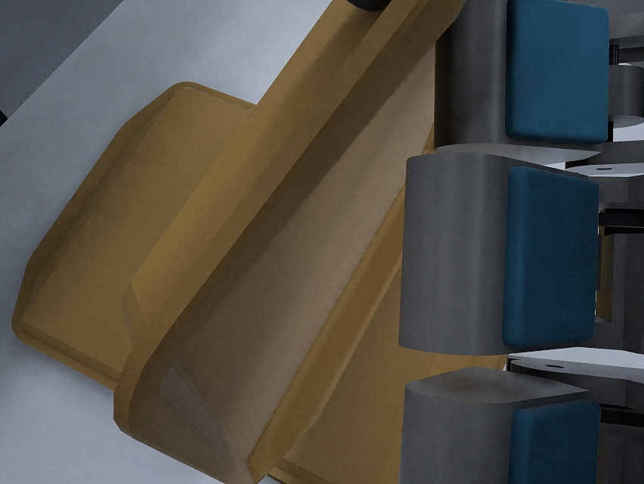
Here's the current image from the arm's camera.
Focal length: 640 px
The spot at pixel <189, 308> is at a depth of 8.5 cm.
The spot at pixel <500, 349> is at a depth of 7.7 cm.
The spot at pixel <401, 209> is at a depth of 51.3 cm.
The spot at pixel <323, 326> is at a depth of 46.2 cm.
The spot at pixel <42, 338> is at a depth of 57.6 cm.
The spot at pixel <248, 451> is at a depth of 40.1 cm.
